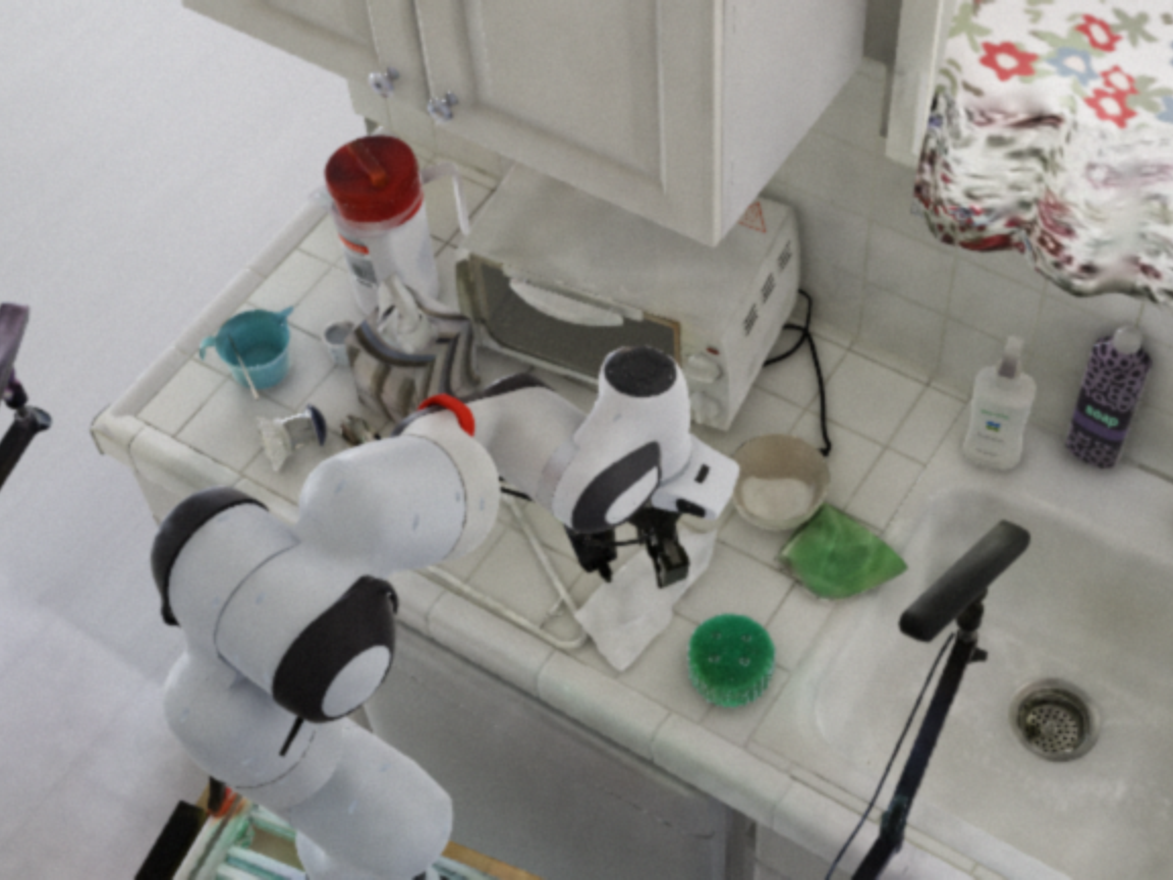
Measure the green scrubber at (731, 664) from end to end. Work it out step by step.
True size: about 10.7 cm
Opposite edges: (731, 613), (731, 706)
Size in the image = 706 - 613 = 93 px
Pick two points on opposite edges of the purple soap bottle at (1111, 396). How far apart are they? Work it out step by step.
True size: about 6.7 cm
Opposite edges: (1081, 386), (1138, 405)
Size in the image = sqrt((1138 - 1081)^2 + (405 - 386)^2) = 60 px
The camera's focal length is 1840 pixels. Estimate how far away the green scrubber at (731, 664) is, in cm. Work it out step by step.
Distance = focal length * true size / size in the image = 1840 * 10.7 / 93 = 211.7 cm
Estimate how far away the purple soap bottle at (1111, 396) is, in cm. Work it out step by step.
Distance = focal length * true size / size in the image = 1840 * 6.7 / 60 = 205.5 cm
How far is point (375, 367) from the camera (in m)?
2.256
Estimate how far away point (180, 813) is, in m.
2.072
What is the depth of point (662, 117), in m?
1.754
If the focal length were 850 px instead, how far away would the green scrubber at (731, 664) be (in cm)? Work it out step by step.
Distance = focal length * true size / size in the image = 850 * 10.7 / 93 = 97.8 cm
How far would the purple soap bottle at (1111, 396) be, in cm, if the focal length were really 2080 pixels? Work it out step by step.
Distance = focal length * true size / size in the image = 2080 * 6.7 / 60 = 232.3 cm
